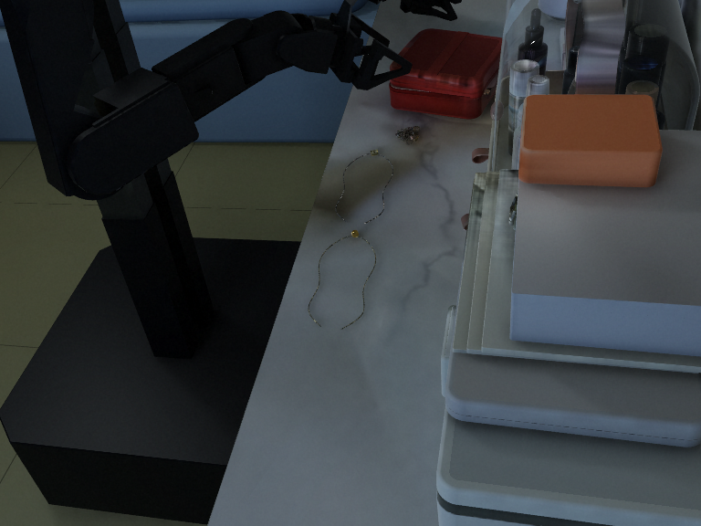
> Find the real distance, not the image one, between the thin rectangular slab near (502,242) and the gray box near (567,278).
0.10 m or so.
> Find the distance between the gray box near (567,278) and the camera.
Roughly 0.49 m.
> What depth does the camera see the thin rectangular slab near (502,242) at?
The depth is 0.59 m.
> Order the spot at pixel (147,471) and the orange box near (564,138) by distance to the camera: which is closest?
Going with the orange box near (564,138).
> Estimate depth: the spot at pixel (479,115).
Depth: 1.13 m.
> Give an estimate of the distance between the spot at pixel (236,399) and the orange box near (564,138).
It comes to 0.99 m.
